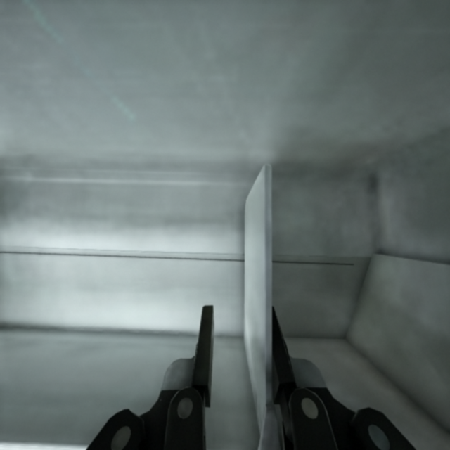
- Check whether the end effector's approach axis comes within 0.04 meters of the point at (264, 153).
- no
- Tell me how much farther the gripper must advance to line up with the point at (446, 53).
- Something like 0.013 meters.
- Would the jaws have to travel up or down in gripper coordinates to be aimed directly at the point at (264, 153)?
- In the gripper's own frame, the vertical direction toward the point at (264, 153) is up.
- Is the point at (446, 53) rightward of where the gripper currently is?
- yes
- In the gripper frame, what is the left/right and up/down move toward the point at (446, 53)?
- Go 0.074 meters to the right and 0.126 meters up.
